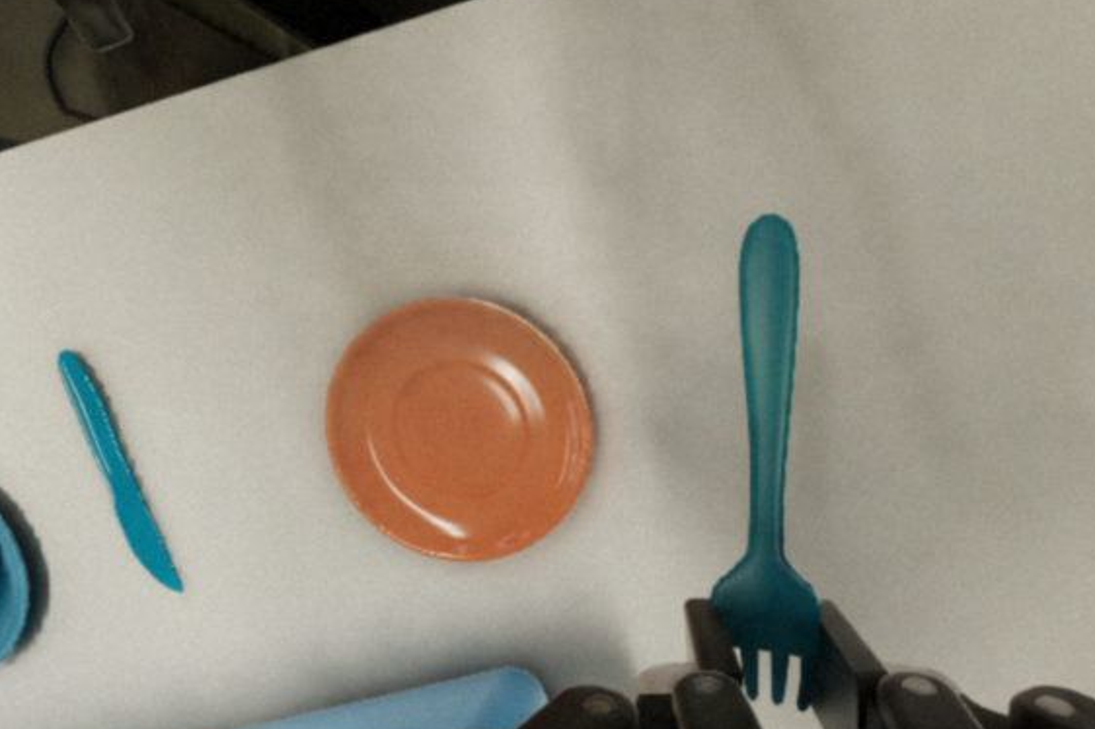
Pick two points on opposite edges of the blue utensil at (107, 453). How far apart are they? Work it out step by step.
True size ≈ 10.1 cm
Edges: (64, 351), (163, 584)
Size in pixels = √((163 - 64)² + (584 - 351)²) = 253 px
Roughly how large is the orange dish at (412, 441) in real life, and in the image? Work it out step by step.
True size ≈ 9.9 cm
Edges: (325, 428), (591, 428)
Size in pixels = 591 - 325 = 266 px
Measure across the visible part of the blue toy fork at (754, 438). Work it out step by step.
True size ≈ 8.7 cm
Edges: (742, 245), (768, 650)
Size in pixels = √((768 - 742)² + (650 - 245)²) = 406 px
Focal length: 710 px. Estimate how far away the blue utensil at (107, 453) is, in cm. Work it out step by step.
Depth = focal length · true size / size in pixels = 710 · 10.1 / 253 = 28.3 cm
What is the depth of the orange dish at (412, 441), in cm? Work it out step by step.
Depth = focal length · true size / size in pixels = 710 · 9.9 / 266 = 26.4 cm
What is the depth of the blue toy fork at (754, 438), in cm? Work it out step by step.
Depth = focal length · true size / size in pixels = 710 · 8.7 / 406 = 15.2 cm
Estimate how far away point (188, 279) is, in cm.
27.0
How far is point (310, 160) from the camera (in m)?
0.26
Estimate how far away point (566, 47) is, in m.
0.24
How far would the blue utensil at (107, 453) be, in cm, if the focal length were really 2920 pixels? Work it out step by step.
Depth = focal length · true size / size in pixels = 2920 · 10.1 / 253 = 116.6 cm
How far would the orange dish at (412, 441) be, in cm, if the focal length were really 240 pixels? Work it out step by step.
Depth = focal length · true size / size in pixels = 240 · 9.9 / 266 = 8.9 cm
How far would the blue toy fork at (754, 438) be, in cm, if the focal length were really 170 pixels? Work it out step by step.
Depth = focal length · true size / size in pixels = 170 · 8.7 / 406 = 3.6 cm
